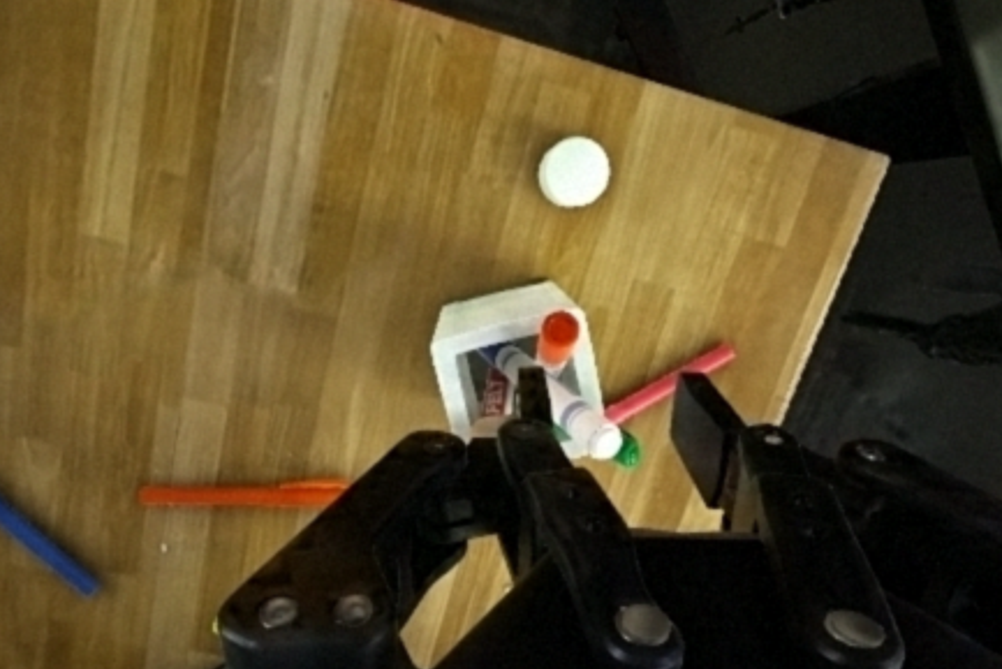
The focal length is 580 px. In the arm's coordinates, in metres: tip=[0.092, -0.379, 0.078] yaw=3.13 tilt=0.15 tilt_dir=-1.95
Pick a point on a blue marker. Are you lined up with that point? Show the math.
Blue marker: at (5, 517)
Going straight down, the gripper lands at: (573, 349)
Offset right in the image: about -0.324 m
Offset up in the image: about -0.133 m
Image right, in the arm's axes = (cos(yaw), sin(yaw)) = (cos(3.13), sin(3.13)) = (-1.000, 0.012)
Image up, in the arm's axes = (-sin(yaw), cos(yaw)) = (-0.012, -1.000)
Move = offset right * image right + offset up * image up = -0.324 * (-1.000, 0.012) + (-0.133) * (-0.012, -1.000) = (0.326, 0.129) m
Goal = tip + move = (0.092, -0.379) + (0.326, 0.129) = (0.418, -0.250) m
Length of the move = sqrt(0.326^2 + 0.129^2) = 0.351 m
Lined up (within 0.02 m)? 0.351 >= 0.02, so no
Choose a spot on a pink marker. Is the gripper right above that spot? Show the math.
Pink marker: at (665, 385)
Going straight down, the gripper lands at: (573, 349)
Offset right in the image: about 0.077 m
Offset up in the image: about -0.047 m
Image right, in the arm's axes = (cos(yaw), sin(yaw)) = (cos(3.13), sin(3.13)) = (-1.000, 0.012)
Image up, in the arm's axes = (-sin(yaw), cos(yaw)) = (-0.012, -1.000)
Move = offset right * image right + offset up * image up = 0.077 * (-1.000, 0.012) + (-0.047) * (-0.012, -1.000) = (-0.076, 0.048) m
Goal = tip + move = (0.092, -0.379) + (-0.076, 0.048) = (0.016, -0.331) m
Length of the move = sqrt((-0.076)^2 + 0.048^2) = 0.090 m
Lined up (within 0.02 m)? 0.090 >= 0.02, so no
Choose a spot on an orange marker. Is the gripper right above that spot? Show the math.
Orange marker: at (167, 498)
Going straight down, the gripper lands at: (573, 349)
Offset right in the image: about -0.226 m
Offset up in the image: about -0.121 m
Image right, in the arm's axes = (cos(yaw), sin(yaw)) = (cos(3.13), sin(3.13)) = (-1.000, 0.012)
Image up, in the arm's axes = (-sin(yaw), cos(yaw)) = (-0.012, -1.000)
Move = offset right * image right + offset up * image up = -0.226 * (-1.000, 0.012) + (-0.121) * (-0.012, -1.000) = (0.227, 0.118) m
Goal = tip + move = (0.092, -0.379) + (0.227, 0.118) = (0.319, -0.261) m
Length of the move = sqrt(0.227^2 + 0.118^2) = 0.256 m
Lined up (within 0.02 m)? 0.256 >= 0.02, so no
